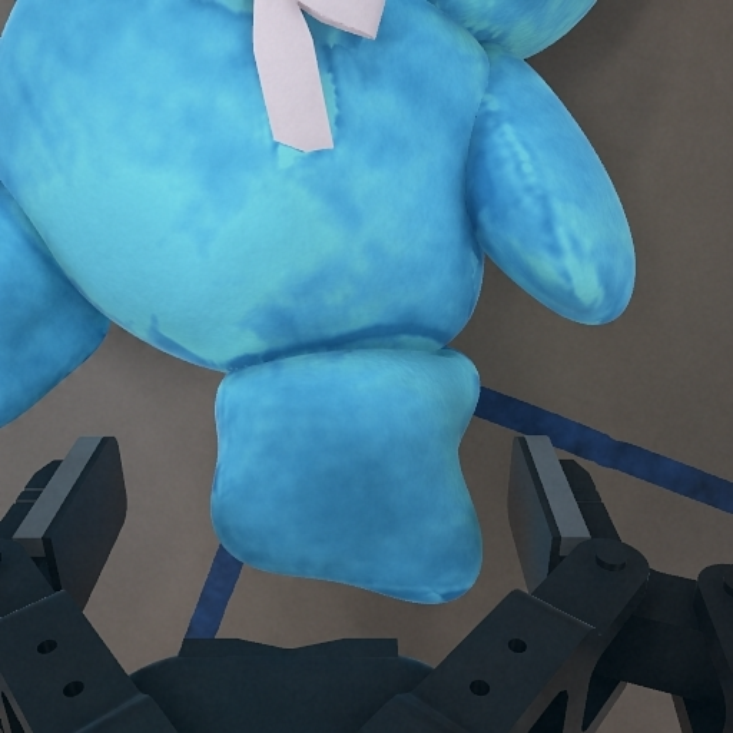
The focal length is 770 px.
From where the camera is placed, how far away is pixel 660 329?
233mm

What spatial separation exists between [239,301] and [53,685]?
0.073 metres

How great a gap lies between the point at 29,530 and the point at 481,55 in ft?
0.404

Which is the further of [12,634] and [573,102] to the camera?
[573,102]

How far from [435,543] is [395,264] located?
54mm

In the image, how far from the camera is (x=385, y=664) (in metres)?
0.105

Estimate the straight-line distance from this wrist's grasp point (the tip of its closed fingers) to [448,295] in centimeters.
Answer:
4.9

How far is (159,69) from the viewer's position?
0.424 feet

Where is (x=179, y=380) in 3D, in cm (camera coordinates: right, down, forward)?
(-5.9, 0.4, 24.1)

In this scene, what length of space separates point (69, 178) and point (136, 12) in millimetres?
32

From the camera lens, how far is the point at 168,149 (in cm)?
13.3

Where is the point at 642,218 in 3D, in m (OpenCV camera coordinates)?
(0.081, -0.044, 0.225)

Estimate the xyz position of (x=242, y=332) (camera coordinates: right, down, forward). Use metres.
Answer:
(-0.024, -0.007, 0.149)

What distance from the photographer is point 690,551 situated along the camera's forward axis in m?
0.249

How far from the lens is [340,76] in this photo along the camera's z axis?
135 millimetres

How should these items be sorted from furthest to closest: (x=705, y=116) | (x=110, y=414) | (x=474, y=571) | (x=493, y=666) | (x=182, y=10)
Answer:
(x=110, y=414) → (x=705, y=116) → (x=474, y=571) → (x=182, y=10) → (x=493, y=666)

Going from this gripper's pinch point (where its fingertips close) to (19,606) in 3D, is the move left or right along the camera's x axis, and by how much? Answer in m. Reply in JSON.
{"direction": "left", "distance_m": 0.041}

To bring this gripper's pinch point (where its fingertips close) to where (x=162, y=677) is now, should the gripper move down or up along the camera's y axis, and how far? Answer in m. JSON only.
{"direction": "down", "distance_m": 0.021}

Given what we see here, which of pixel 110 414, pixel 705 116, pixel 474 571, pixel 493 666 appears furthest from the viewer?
pixel 110 414

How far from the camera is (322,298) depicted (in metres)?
0.144

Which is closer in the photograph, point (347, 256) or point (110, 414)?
point (347, 256)

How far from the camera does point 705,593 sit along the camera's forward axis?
11.7 centimetres

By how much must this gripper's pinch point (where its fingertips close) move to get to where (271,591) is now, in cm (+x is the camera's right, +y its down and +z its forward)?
(-2.1, 5.5, 8.2)

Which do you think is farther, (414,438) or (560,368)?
(560,368)

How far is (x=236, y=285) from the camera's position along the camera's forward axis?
14.2 cm

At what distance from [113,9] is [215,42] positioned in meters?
0.018
